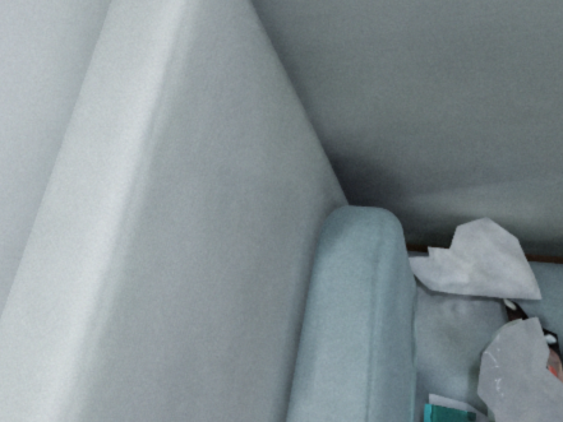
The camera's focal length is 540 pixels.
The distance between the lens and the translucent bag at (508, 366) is 0.65 m.
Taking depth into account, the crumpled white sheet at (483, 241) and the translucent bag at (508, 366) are 0.21 m apart.
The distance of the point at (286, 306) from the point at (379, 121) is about 0.23 m.
